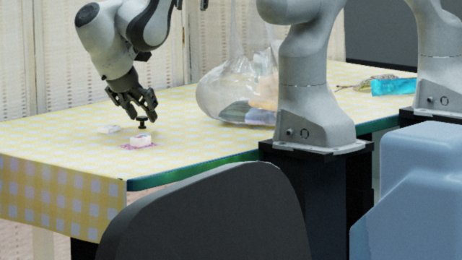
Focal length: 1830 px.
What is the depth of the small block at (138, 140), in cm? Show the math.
Real span ≈ 4.9 cm
Edge pixels: (129, 140), (150, 140)
Apparent span = 150 - 129 = 21 px
Depth = focal length × real span / apparent span = 1830 × 4.9 / 21 = 427.0 cm
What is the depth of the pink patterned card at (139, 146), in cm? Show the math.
Real span ≈ 9.7 cm
Edge pixels: (119, 147), (160, 145)
Apparent span = √((160 - 119)² + (147 - 145)²) = 41 px
Depth = focal length × real span / apparent span = 1830 × 9.7 / 41 = 433.0 cm
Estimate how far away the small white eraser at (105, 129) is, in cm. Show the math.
Real span ≈ 5.7 cm
Edge pixels: (97, 132), (119, 125)
Apparent span = √((119 - 97)² + (132 - 125)²) = 23 px
Depth = focal length × real span / apparent span = 1830 × 5.7 / 23 = 453.5 cm
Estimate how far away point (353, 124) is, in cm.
415.0
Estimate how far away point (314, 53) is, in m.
4.126
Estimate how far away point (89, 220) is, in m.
4.024
